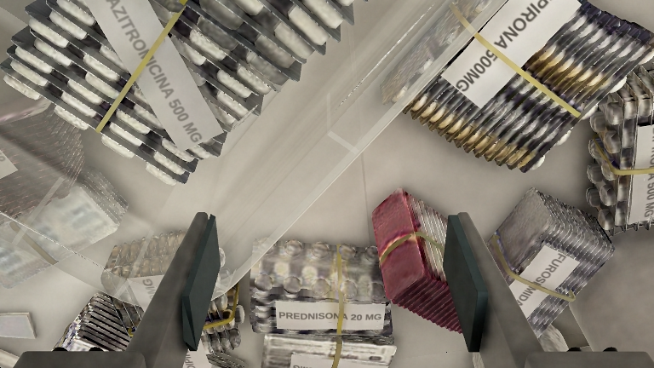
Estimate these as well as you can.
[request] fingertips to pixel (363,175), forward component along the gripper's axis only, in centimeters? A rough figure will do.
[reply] Estimated 15 centimeters.
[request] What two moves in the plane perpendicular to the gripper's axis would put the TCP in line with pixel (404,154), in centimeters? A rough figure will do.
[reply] You'd move 5 centimeters right and 4 centimeters down.
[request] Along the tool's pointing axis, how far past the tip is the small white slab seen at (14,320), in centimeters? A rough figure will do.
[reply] 15 centimeters from the fingertips.
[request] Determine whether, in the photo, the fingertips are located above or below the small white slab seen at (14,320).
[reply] The fingertips appear above the small white slab seen at (14,320) in the photo.
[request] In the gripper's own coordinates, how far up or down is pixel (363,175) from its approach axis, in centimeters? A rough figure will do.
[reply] You'd move 5 centimeters down.
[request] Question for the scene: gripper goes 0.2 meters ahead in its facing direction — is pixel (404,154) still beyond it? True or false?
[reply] false
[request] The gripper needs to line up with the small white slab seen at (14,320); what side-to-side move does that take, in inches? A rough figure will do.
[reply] 9 inches left, approximately.
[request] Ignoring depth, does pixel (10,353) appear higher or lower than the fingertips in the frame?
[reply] In the frame, pixel (10,353) appears lower than the fingertips.
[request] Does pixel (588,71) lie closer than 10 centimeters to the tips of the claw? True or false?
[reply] false
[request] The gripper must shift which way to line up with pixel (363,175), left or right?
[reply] Right for pixel (363,175).
